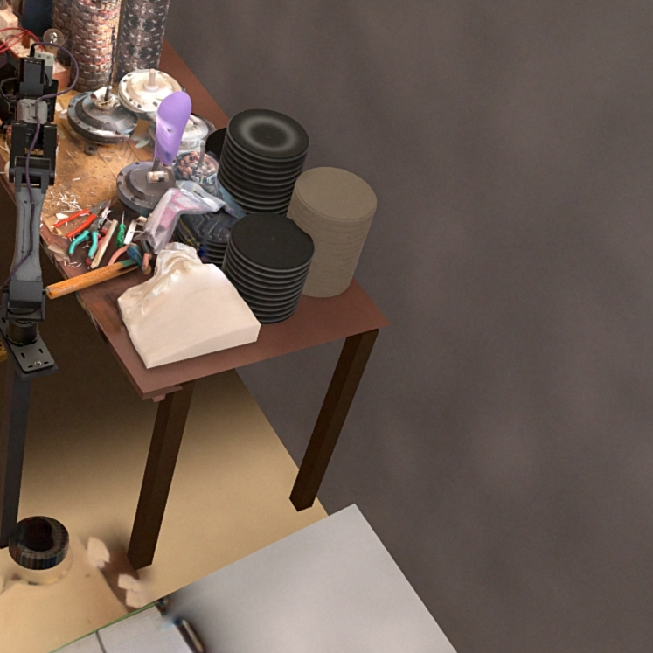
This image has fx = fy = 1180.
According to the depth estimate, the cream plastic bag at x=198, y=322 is 8.7 feet from the camera.
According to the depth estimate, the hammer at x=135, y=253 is 9.2 feet from the camera.
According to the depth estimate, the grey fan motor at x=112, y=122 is 10.1 feet from the camera.
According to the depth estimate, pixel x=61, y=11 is 10.5 feet from the camera.
